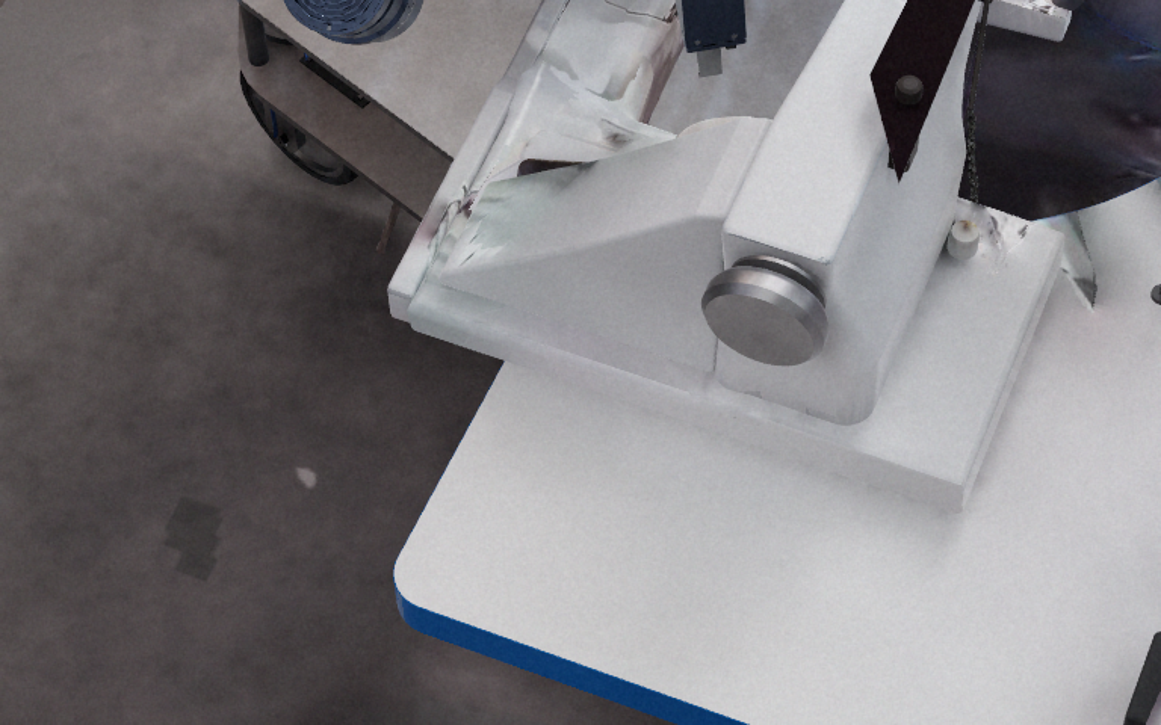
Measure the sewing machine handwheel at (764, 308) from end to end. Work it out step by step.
Actual size ≈ 8.4 cm
Edge pixels: (710, 281), (826, 339)
Size in the image = √((826 − 710)² + (339 − 281)²) = 130 px
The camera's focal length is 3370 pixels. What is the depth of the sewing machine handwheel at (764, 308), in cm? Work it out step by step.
Depth = focal length × actual size / size in the image = 3370 × 8.4 / 130 = 217.8 cm
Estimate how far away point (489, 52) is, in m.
3.041
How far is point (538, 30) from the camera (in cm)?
257.1
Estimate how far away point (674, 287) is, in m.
2.315
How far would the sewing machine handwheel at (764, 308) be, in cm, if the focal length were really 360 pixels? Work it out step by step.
Depth = focal length × actual size / size in the image = 360 × 8.4 / 130 = 23.3 cm
